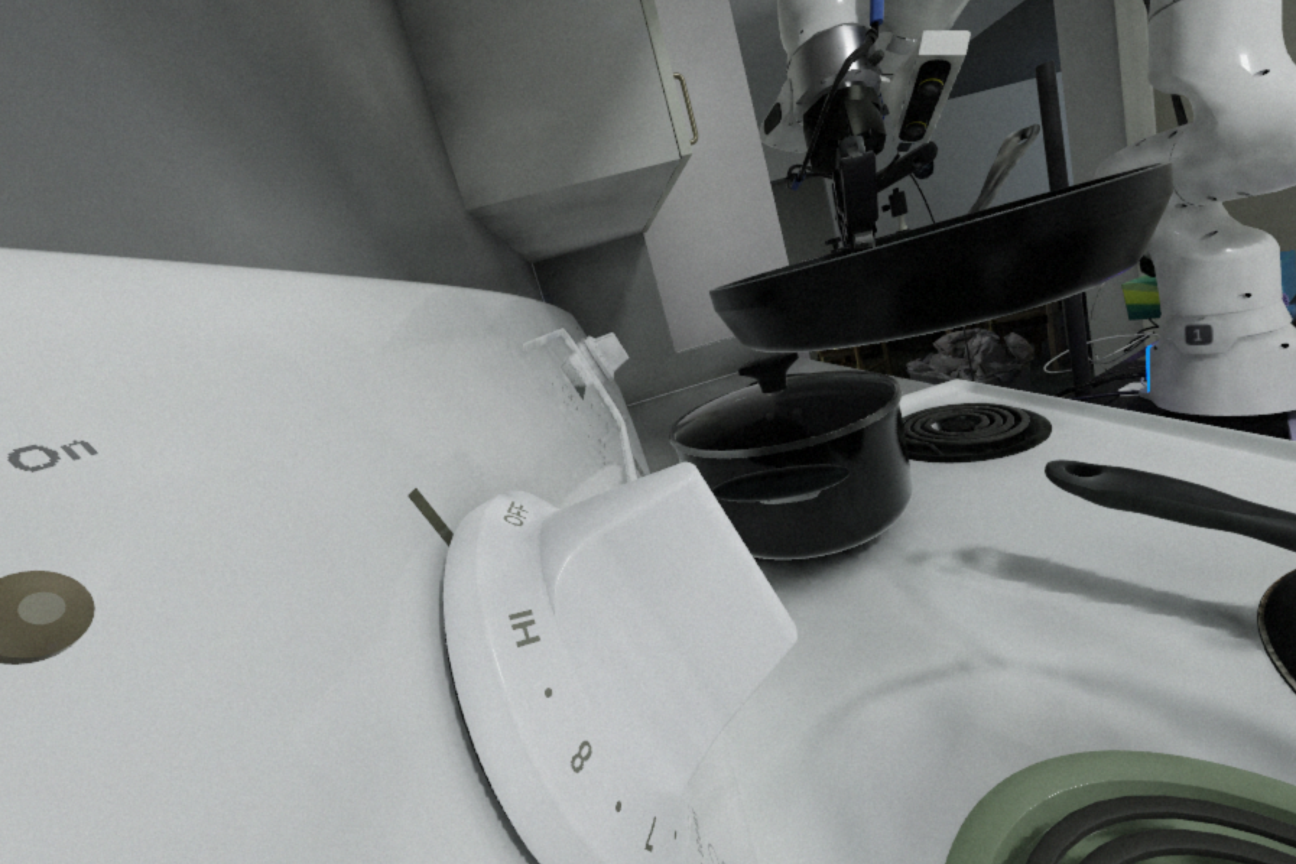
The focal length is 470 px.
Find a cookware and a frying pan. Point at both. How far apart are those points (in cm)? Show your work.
Cookware: at (747, 431), depth ≈ 40.9 cm
Frying pan: at (1025, 269), depth ≈ 21.1 cm
Difference across the image ≈ 13.1 cm
Depth difference = 40.9 − 21.1 = 19.8 cm
Straight-line distance = √(difference across the image² + depth difference²) = √(13.1² + 19.8²) = 23.7 cm
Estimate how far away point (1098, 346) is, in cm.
166.9
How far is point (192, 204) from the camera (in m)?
0.172
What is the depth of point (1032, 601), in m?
0.322
